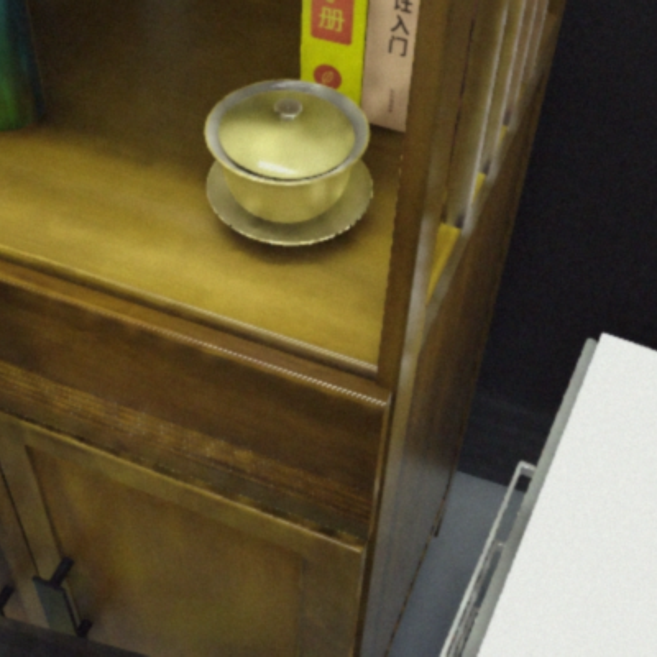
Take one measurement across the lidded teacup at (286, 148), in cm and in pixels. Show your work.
Actual size ≈ 9.5 cm
Endpoints: (225, 179), (362, 110)
Apparent size = √((362 − 225)² + (179 − 110)²) = 153 px
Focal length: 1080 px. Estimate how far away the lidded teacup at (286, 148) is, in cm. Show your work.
Distance = focal length × actual size / apparent size = 1080 × 9.5 / 153 = 67.1 cm
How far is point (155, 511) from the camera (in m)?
0.831
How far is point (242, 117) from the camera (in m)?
0.645
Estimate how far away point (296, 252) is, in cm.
67.7
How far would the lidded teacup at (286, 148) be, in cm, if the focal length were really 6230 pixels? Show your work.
Distance = focal length × actual size / apparent size = 6230 × 9.5 / 153 = 386.8 cm
